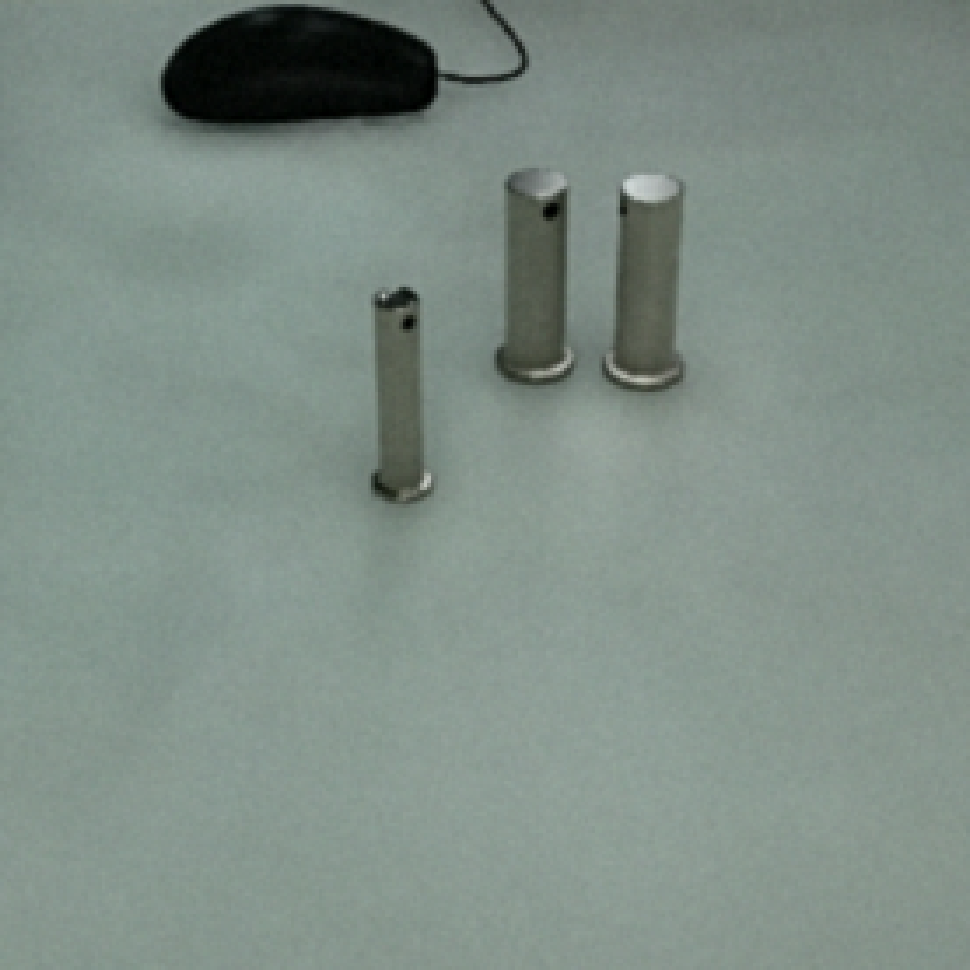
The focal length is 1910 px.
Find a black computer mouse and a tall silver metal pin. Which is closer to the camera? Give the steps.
Black computer mouse: pixel (316, 64), depth ~ 74.5 cm
Tall silver metal pin: pixel (649, 348), depth ~ 58.1 cm
Comparison: 58.1 < 74.5
Answer: tall silver metal pin
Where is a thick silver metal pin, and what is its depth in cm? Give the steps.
Pixel: (544, 246)
Edge pixels: (534, 168), (534, 384)
Apparent size = 384 - 168 = 216 px
Actual size ~ 6.7 cm
Depth = focal length * actual size / apparent size = 1910 * 6.7 / 216 = 59.2 cm
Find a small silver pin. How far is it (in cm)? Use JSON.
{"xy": [400, 334], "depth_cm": 51.5}
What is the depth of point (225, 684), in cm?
48.4
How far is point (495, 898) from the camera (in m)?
0.421
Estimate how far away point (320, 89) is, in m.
0.747
